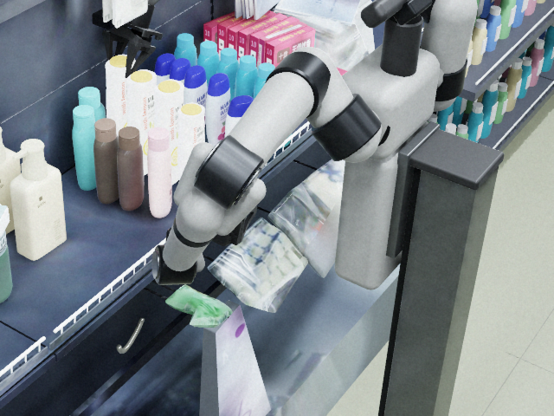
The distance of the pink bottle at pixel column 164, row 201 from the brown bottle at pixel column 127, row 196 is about 0.2 ft.
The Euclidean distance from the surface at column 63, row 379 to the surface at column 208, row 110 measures 2.4 ft.
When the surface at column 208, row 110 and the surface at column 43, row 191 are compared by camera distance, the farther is the surface at column 208, row 110.
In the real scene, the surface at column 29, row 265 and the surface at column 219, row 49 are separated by 2.5 ft, point to point.
